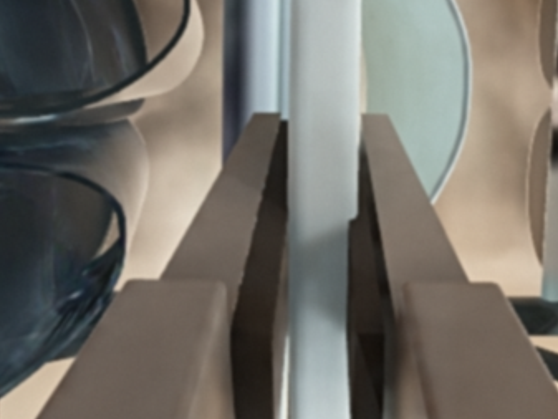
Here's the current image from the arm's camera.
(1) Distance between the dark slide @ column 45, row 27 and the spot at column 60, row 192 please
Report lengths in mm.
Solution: Close to 91 millimeters.
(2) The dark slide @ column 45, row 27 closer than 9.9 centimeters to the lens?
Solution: No.
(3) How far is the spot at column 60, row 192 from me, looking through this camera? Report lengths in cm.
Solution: Close to 29 centimeters.
